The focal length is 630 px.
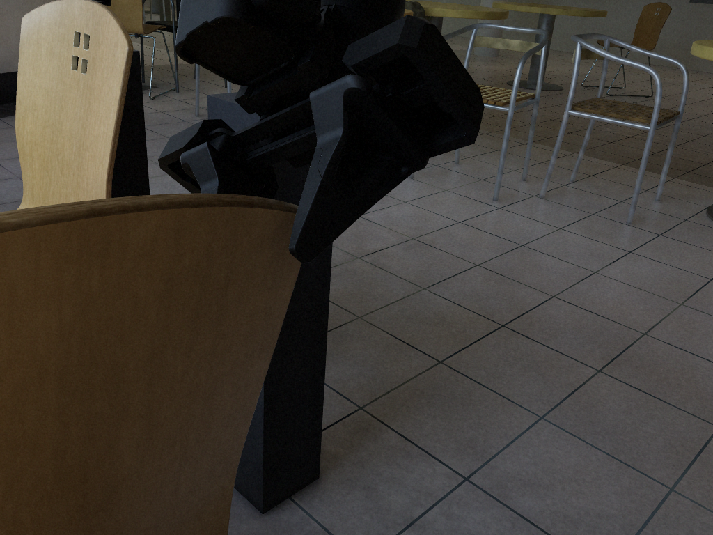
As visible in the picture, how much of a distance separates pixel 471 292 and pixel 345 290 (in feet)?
1.353

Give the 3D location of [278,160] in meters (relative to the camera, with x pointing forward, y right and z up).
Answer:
(0.346, -0.042, 0.058)

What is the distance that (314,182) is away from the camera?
0.905ft

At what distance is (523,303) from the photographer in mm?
2007

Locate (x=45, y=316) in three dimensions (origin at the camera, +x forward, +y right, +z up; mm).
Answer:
(216, -106, -17)

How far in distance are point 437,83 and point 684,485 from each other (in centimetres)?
133.6

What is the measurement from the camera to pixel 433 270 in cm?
218.4

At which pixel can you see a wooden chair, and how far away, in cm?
(74,145), 110.0 cm

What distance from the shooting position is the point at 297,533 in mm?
1133

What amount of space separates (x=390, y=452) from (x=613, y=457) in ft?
1.593

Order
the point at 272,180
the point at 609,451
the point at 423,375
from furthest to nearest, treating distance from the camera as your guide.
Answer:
the point at 423,375 → the point at 609,451 → the point at 272,180

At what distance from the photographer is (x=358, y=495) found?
48.20 inches

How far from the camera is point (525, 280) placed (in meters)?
2.164

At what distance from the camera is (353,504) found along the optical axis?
1.202 m

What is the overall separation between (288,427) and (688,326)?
1404 millimetres

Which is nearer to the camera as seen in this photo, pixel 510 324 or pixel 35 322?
pixel 35 322

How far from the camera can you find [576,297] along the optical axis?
2069mm

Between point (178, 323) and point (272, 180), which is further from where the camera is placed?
point (272, 180)
